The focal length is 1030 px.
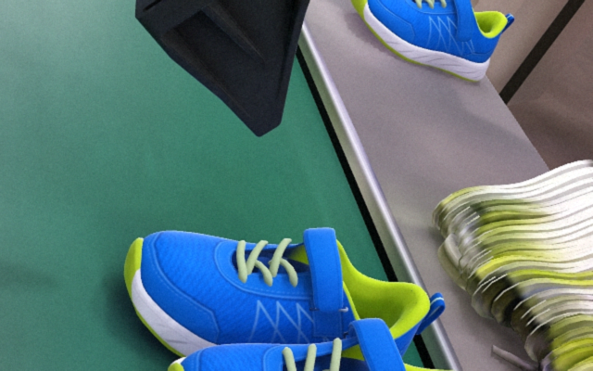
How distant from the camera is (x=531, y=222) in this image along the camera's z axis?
70.2cm

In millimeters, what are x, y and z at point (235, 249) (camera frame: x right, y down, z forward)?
(-32, 34, 538)

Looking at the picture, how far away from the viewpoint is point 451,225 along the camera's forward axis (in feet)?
2.323

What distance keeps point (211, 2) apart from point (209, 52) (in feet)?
0.091

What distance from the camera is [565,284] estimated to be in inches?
25.43

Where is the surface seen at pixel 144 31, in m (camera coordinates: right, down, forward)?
(-0.118, -0.119, 0.794)

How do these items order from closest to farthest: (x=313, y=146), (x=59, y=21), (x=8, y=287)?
(x=8, y=287) < (x=59, y=21) < (x=313, y=146)

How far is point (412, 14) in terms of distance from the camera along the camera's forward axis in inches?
37.98

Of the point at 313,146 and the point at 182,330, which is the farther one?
the point at 313,146

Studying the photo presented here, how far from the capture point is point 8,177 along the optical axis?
56.5 cm

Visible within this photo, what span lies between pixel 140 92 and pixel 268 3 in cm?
32.6

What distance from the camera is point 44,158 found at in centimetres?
59.7

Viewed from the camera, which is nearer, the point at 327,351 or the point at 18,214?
the point at 327,351

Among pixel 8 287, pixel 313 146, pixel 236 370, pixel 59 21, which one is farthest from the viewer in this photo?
pixel 313 146

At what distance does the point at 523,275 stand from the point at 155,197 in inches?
9.14

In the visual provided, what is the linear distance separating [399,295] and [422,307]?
1.9 cm

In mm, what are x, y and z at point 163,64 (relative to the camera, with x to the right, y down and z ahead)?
(-99, -90, 767)

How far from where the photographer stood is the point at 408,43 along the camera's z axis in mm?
968

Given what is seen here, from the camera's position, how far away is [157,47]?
0.783 meters

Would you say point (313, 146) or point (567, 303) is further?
point (313, 146)

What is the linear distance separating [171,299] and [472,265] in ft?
0.789

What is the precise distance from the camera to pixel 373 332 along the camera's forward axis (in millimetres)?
485

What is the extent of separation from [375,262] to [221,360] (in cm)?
24.9
